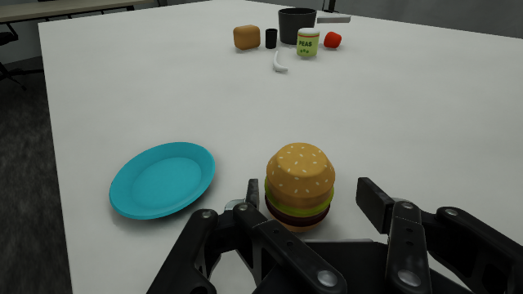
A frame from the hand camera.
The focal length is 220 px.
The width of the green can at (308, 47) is 44 millimetres.
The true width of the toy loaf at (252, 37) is 65 millimetres.
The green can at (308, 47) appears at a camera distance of 463 millimetres.
